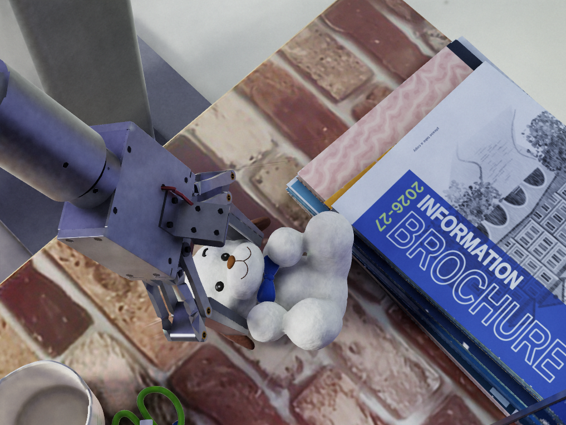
range the green scissors at (182, 419) to pixel (212, 144): 10.0 in
relative depth pixel (136, 6) wrt pixel (84, 9): 26.1 in
closest to lens, pixel (471, 225) or pixel (523, 76): Pixel (471, 225)
closer to camera (pixel (479, 83) vs pixel (163, 3)): Pixel (479, 83)
depth of the green scissors at (182, 419): 28.6 in
pixel (523, 76) ↔ the dark blue booklet at (392, 275) distance: 44.6 in
